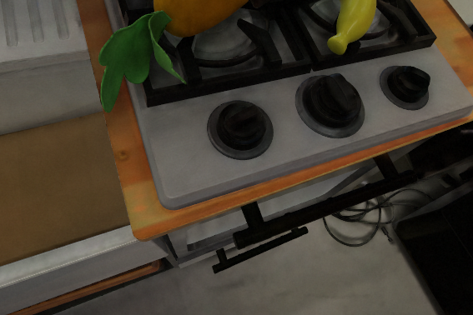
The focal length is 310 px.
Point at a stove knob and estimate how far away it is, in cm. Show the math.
Location: (244, 129)
Edges: (216, 126), (265, 126)
Apparent size = 265 - 216 = 49 px
Actual size ≈ 3.6 cm
Depth = focal length · actual size / apparent size = 310 · 3.6 / 49 = 22.8 cm
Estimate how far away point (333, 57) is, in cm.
26.1
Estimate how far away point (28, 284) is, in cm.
20.7
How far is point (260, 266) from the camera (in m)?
0.75
